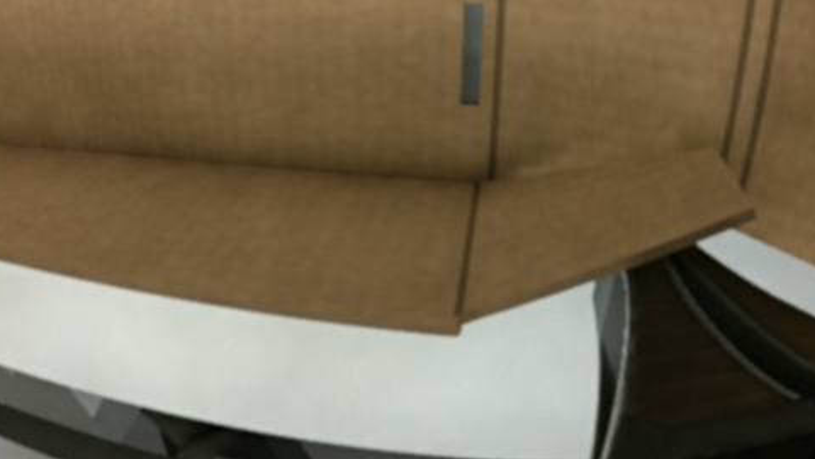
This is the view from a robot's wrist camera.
point (445, 14) left or right of hand: left
point (411, 420) left or right of hand: left
point (445, 14) approach depth from the gripper tips (cm): 4
gripper advance to level with point (411, 420) (cm): 4
